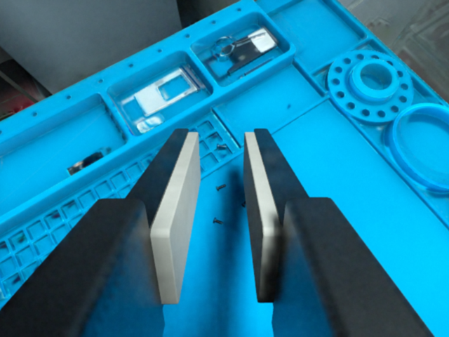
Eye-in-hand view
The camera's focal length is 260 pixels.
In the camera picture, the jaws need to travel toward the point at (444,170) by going down.
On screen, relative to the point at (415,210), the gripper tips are higher.
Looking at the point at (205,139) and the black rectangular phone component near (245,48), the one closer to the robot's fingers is the point at (205,139).
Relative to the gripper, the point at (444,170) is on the right.
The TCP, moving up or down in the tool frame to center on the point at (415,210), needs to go 1.1 in down.
